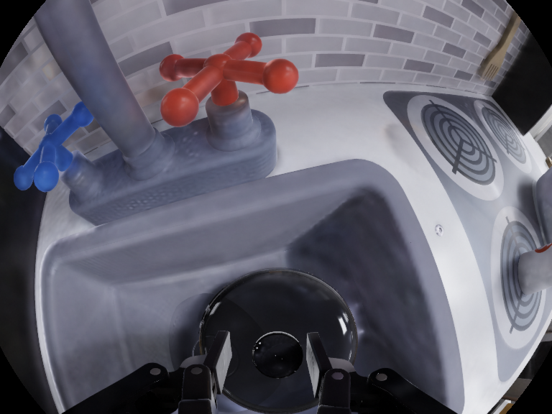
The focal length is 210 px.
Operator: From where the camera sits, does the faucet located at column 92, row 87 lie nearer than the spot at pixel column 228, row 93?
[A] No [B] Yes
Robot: B
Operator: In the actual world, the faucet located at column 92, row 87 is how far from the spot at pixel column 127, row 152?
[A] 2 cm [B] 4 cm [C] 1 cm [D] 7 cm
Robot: B
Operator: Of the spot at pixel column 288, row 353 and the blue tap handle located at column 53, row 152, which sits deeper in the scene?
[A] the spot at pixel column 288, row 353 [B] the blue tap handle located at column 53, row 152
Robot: A
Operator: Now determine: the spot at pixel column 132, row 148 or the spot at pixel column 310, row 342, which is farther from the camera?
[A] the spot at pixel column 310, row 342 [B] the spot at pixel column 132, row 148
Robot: A
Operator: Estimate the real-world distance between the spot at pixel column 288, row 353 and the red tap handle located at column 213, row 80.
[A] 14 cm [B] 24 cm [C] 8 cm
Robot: A
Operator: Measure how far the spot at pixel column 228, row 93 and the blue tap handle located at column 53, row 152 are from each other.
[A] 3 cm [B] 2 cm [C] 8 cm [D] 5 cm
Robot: C
